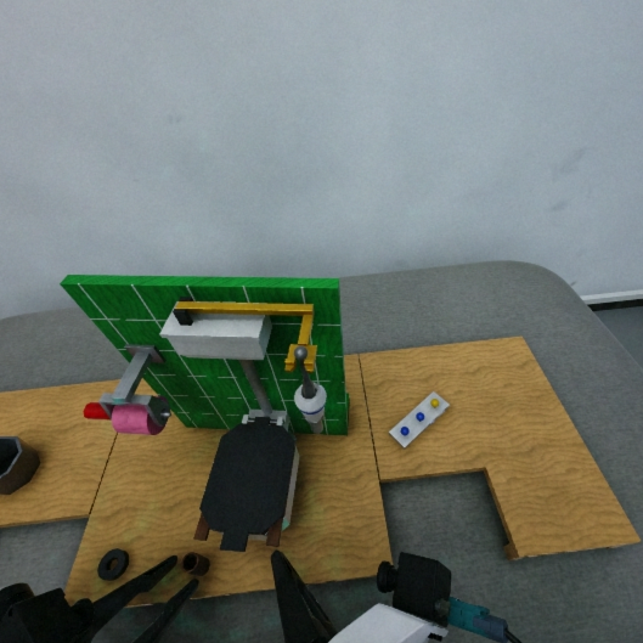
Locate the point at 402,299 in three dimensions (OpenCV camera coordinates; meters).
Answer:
(0.138, -0.036, 0.570)

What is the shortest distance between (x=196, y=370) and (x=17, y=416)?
0.310 metres

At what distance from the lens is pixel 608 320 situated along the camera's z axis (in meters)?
0.923

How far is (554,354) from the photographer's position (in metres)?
0.475

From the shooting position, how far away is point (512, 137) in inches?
23.37

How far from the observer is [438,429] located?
1.278 feet

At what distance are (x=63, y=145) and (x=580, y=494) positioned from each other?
84.2cm

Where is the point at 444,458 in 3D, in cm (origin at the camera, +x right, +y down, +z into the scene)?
(13.5, 15.0, 36.8)

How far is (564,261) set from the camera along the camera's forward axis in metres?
0.817

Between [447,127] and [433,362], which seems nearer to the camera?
[433,362]

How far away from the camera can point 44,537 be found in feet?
1.232

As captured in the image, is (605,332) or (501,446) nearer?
(501,446)

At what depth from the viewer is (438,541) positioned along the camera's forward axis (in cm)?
34.5

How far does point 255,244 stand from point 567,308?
58.6 centimetres

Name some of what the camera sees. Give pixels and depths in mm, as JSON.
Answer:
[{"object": "green upright panel", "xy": [224, 381], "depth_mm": 328}, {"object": "bin", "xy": [13, 466], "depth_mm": 376}, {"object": "ring", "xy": [106, 569], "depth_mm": 327}, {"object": "white tapered cylinder", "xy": [312, 405], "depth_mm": 226}]

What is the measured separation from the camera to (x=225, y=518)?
0.288 m

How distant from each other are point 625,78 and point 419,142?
333 mm

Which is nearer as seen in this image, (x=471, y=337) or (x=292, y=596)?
(x=292, y=596)
